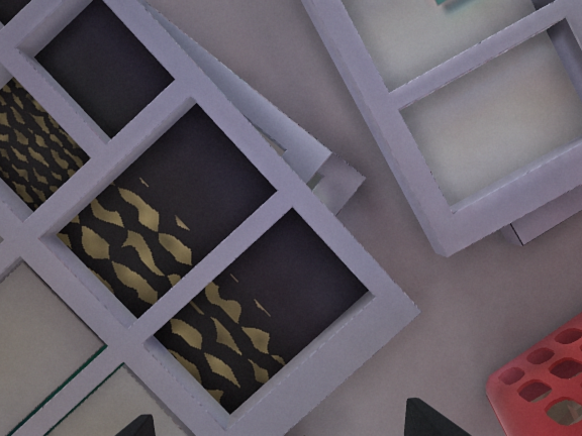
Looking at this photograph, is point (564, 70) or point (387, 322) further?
point (564, 70)

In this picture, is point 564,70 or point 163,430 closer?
point 163,430

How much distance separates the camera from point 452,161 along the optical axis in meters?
0.205

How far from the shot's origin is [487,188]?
202mm

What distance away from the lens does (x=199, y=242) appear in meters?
0.191

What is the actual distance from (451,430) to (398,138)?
136 millimetres

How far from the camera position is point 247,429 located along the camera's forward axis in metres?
0.183

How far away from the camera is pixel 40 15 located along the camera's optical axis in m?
0.171

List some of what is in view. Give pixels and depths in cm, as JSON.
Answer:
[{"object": "red basket", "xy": [550, 354], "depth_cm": 22.4}]

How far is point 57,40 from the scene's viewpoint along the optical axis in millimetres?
184

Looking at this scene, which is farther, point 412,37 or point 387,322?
point 412,37

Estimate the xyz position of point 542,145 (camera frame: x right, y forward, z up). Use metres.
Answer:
(0.129, 0.205, 0.037)

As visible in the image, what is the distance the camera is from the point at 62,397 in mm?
181

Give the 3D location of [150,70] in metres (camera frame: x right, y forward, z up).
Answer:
(-0.065, 0.185, 0.068)

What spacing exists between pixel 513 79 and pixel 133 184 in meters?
0.196

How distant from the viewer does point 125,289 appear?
0.628 ft

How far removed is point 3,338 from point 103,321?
48 millimetres

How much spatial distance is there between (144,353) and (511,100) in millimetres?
217
